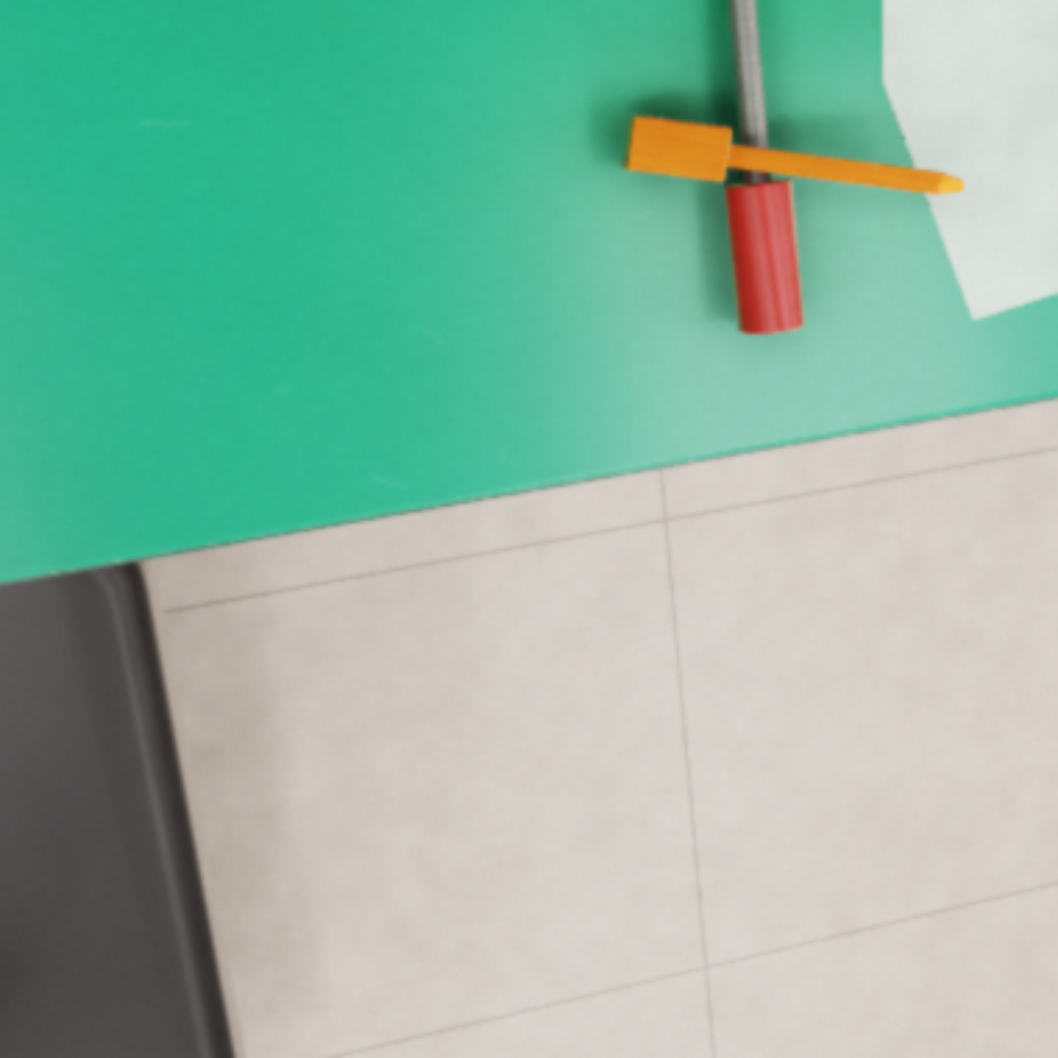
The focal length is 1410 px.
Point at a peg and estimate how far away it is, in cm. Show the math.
Location: (703, 157)
Endpoints: (624, 141), (963, 185)
Apparent size = sqrt((963 - 624)^2 + (185 - 141)^2) = 342 px
Real size ≈ 7.7 cm
Depth = focal length * real size / apparent size = 1410 * 7.7 / 342 = 31.7 cm
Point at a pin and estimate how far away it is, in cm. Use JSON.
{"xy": [755, 201], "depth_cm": 31.7}
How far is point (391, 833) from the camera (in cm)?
125.3
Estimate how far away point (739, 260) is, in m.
0.32
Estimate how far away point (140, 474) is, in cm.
31.7
